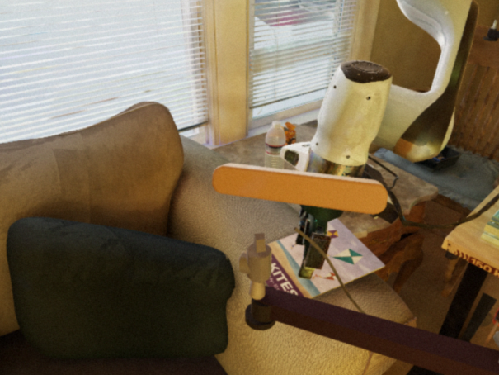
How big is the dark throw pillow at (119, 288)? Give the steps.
True size ≈ 43.0 cm
Opposite edges: (12, 288), (234, 288)
Size in pixels = 234 − 12 = 222 px
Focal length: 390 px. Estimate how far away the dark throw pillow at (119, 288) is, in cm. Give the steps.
Depth = focal length × true size / size in pixels = 390 × 43.0 / 222 = 75.5 cm
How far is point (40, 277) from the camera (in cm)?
74.0
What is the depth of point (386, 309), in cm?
70.1
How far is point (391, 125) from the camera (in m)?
0.574
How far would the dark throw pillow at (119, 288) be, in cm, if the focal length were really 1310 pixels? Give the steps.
Depth = focal length × true size / size in pixels = 1310 × 43.0 / 222 = 253.7 cm
